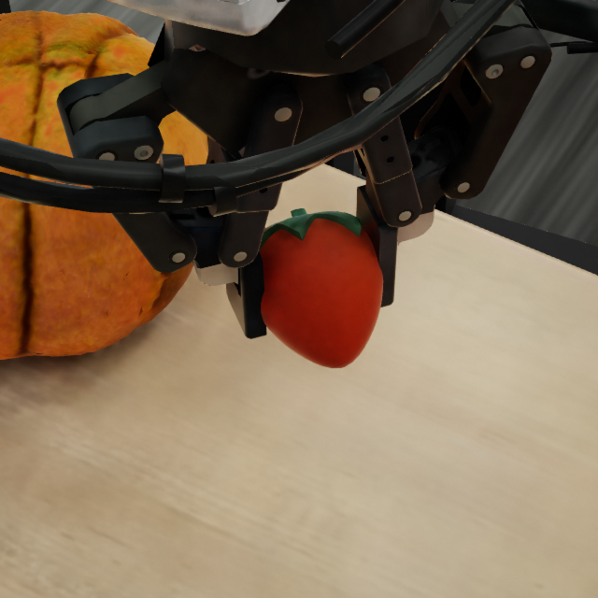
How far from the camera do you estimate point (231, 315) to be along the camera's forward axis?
65.2cm

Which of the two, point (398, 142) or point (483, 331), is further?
point (483, 331)

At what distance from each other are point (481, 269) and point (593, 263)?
4.084 feet

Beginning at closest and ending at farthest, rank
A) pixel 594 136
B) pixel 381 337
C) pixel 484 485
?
pixel 484 485 → pixel 381 337 → pixel 594 136

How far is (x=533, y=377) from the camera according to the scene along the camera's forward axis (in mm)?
632

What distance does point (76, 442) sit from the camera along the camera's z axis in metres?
0.613

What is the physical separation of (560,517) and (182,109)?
0.249m

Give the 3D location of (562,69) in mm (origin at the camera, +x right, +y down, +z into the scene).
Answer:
(366, -319, 2223)

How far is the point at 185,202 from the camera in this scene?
299 mm

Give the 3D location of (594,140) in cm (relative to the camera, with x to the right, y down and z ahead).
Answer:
(39.5, -21.1, 213.3)

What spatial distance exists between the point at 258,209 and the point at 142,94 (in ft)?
0.161

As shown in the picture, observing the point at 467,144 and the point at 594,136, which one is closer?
the point at 467,144

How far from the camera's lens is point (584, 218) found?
2044 millimetres

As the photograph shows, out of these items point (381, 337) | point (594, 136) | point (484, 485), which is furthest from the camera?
point (594, 136)

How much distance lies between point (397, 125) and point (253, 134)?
0.041m

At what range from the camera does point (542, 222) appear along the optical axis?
6.692ft

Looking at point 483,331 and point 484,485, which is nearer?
point 484,485

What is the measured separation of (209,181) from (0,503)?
329 millimetres

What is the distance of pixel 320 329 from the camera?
483 mm

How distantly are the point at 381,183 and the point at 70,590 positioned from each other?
0.681 feet

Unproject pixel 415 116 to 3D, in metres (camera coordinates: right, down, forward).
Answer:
(0.129, -0.203, 1.778)

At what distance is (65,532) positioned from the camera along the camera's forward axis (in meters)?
0.588

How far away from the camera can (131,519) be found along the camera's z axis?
59.1cm
